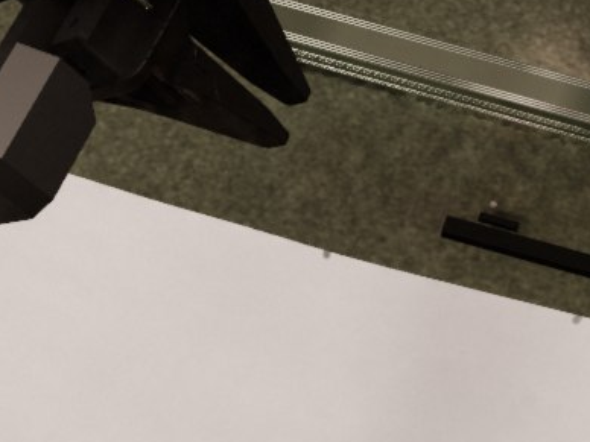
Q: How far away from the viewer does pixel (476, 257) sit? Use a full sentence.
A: Pixel (476, 257) sits 1.50 m from the camera.
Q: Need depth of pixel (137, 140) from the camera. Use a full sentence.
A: Judging by eye, pixel (137, 140) is 1.57 m from the camera.
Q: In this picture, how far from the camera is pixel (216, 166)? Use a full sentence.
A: The camera is separated from pixel (216, 166) by 1.55 m.
